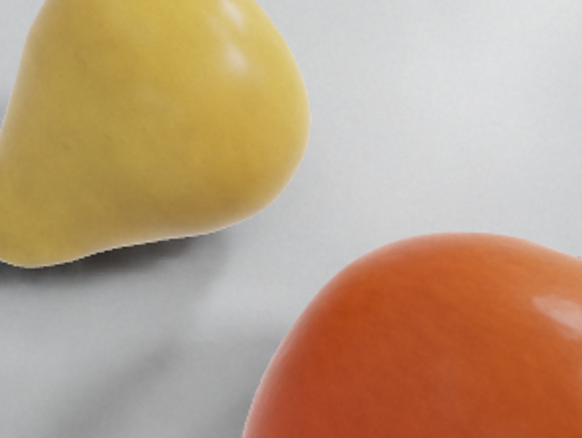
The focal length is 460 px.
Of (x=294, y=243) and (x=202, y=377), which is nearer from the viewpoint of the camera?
(x=202, y=377)

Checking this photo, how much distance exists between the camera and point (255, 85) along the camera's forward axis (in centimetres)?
8.6

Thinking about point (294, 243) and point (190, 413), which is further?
point (294, 243)

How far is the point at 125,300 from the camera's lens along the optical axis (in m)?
0.122

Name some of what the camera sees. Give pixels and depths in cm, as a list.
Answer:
- yellow fruit (137, 158): 8.6 cm

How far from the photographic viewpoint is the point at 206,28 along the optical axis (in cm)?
8.1

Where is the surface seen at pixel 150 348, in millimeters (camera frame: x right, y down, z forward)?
(-34, 30, 118)

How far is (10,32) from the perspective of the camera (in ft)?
0.545

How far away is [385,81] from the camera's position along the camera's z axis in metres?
0.187

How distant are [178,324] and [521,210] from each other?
0.121 metres

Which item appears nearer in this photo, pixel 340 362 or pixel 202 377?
pixel 340 362

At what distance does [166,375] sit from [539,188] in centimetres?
14.1

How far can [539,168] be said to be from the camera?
17.4 cm

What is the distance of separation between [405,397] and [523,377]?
0.040 ft

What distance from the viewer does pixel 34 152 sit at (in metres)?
0.091

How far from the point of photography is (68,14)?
0.268ft

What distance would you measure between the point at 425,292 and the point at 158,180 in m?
0.055

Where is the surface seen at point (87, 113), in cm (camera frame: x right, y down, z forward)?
(-3.8, -2.0, 8.3)
